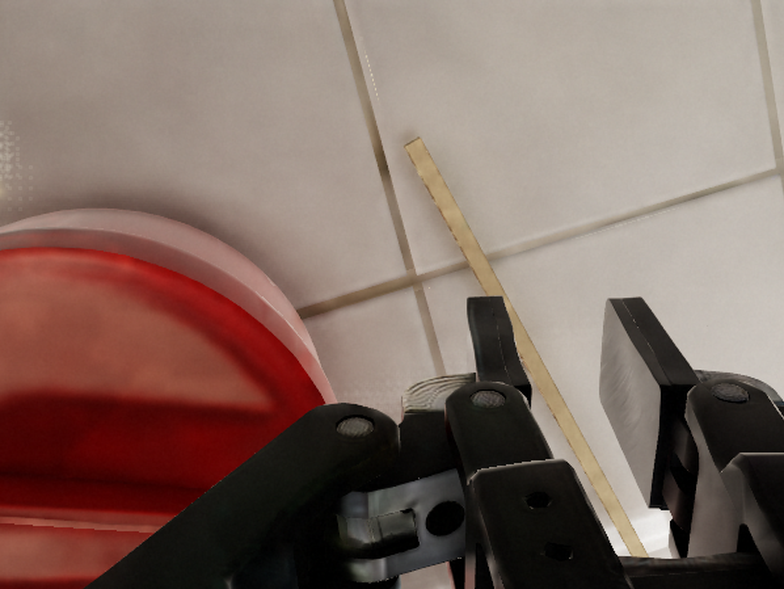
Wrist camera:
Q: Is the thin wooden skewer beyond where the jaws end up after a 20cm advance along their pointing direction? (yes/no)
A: No
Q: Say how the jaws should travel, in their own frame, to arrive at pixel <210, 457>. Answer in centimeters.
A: In the end effector's own frame, reaching pixel <210, 457> takes a move of 6.8cm left, 3.0cm down and 1.2cm forward.
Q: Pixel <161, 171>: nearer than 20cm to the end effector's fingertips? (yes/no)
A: Yes
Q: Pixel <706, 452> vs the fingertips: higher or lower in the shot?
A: Pixel <706, 452> is lower in the shot.
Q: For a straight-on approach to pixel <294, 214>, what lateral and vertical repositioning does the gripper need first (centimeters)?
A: Needs 5.5cm left and 0.2cm up to point at pixel <294, 214>.
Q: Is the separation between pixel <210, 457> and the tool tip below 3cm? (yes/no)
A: No
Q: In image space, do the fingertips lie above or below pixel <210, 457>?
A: The fingertips appear above pixel <210, 457> in the picture.
